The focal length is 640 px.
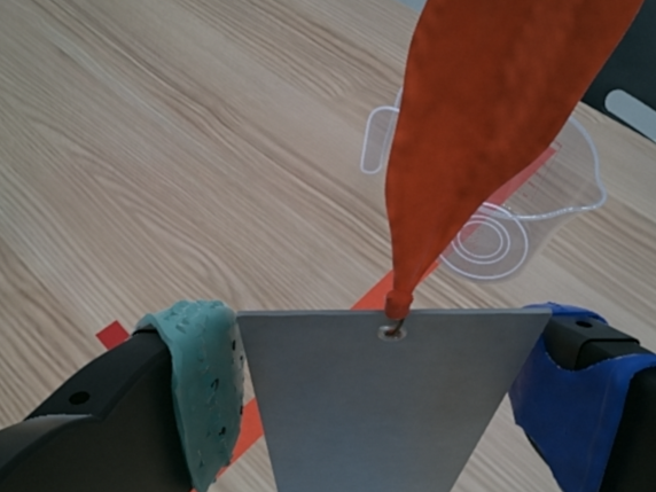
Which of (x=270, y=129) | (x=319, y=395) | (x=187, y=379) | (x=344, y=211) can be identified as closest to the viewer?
(x=187, y=379)

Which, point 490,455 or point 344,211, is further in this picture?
point 344,211

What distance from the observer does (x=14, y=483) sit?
0.190 ft

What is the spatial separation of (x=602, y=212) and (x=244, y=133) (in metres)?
0.260

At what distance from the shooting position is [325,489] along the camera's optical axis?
15.5cm

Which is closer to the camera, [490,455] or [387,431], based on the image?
[387,431]

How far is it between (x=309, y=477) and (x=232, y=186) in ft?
1.070

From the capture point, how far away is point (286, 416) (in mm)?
116

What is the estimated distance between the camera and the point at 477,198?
0.247 ft

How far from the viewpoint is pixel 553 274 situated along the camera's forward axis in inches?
16.31

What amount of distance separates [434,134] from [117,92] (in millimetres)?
482

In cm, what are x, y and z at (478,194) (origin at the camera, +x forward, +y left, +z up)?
(7.5, -1.7, 0.6)

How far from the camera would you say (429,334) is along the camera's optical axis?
0.300ft

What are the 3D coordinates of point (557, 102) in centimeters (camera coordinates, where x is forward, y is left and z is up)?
(6.3, -2.2, 1.4)

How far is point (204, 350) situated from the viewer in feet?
0.296

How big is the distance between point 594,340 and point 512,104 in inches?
2.15

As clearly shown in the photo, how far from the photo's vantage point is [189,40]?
0.542 metres
